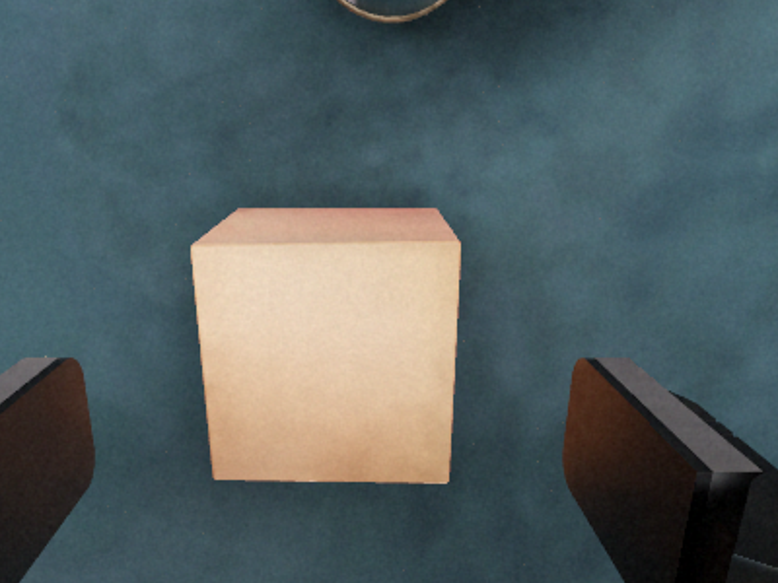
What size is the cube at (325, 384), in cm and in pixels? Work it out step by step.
Real size: about 6.3 cm
Edges: (325, 208), (325, 481)
Size in pixels = 481 - 208 = 273 px
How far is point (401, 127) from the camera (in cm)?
16.0
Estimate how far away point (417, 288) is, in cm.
12.3
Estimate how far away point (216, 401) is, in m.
0.132
